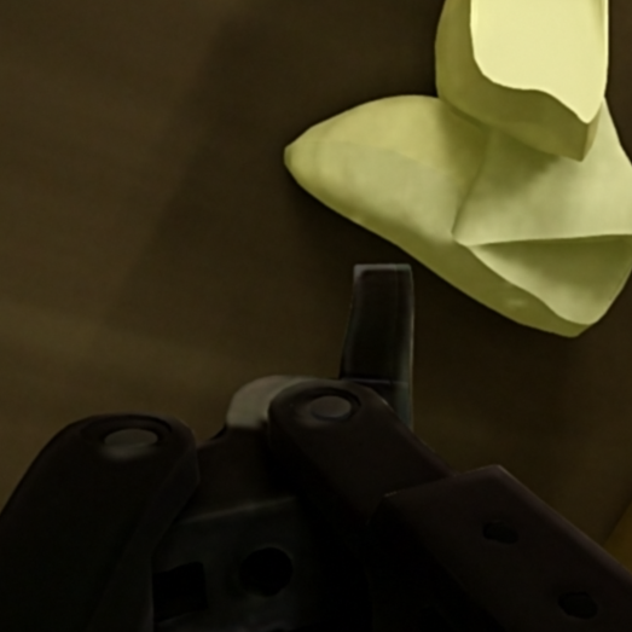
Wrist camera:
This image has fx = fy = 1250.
Input: Relative to the camera, is the yellow cloth at pixel [508, 106] farther off than the surface at [18, 416]?
Output: No
Input: Is it the surface at [494, 247] or the surface at [423, 372] that's farther from the camera?
Output: surface at [423, 372]
Input: What is the depth value of the surface at [540, 595] (meters)? A rough figure will do. Digits only.
Output: 0.09
Input: Looking at this photo, would you say the surface at [1, 245] is nearer to the camera than the surface at [480, 531]?
Output: No
Input: Guess how far the surface at [468, 186] is from the lens. Give it in meters. A rough figure will do. Digits only.
Output: 0.25
